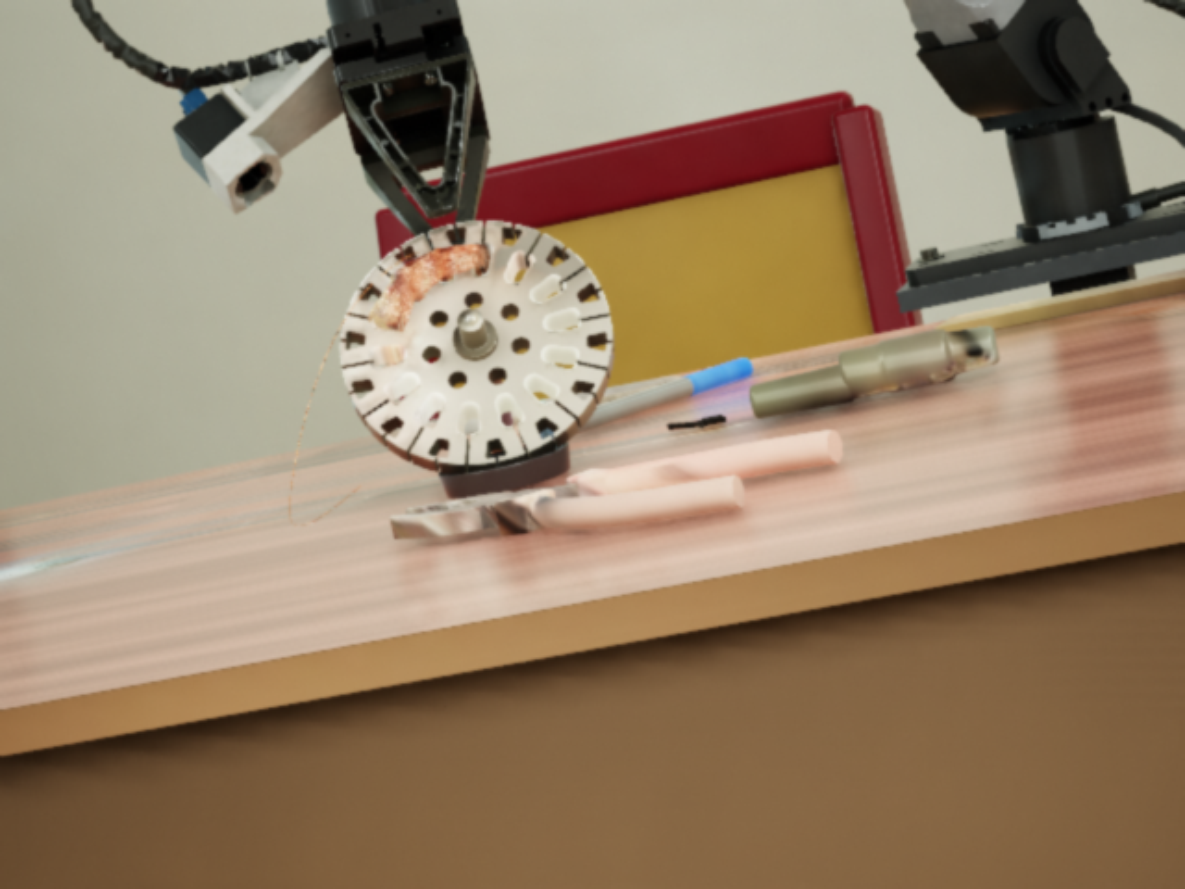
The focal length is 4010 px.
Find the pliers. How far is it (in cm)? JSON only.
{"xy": [667, 476], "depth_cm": 168.8}
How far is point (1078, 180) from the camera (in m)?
2.233
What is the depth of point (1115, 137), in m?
2.247
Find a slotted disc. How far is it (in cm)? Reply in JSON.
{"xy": [402, 302], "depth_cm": 187.7}
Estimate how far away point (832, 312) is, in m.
2.754
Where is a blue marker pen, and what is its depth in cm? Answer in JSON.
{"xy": [639, 406], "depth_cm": 200.8}
